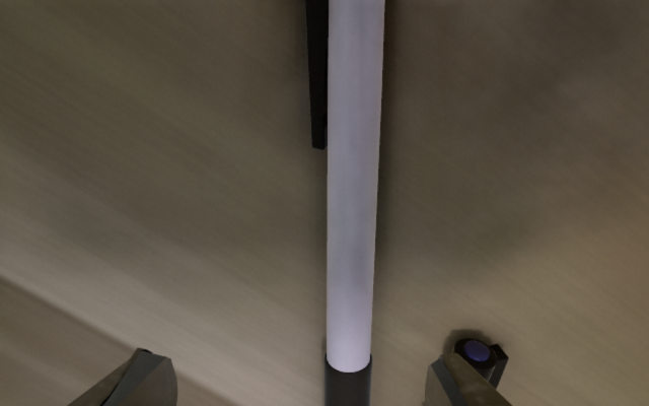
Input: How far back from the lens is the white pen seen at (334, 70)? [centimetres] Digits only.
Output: 11.9
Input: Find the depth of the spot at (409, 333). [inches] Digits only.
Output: 6.3
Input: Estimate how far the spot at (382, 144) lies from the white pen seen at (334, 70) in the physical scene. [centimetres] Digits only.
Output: 2.2
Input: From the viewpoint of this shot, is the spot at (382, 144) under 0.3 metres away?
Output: Yes.
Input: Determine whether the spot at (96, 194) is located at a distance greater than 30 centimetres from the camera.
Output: No.
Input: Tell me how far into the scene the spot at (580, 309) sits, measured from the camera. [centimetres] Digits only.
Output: 15.5
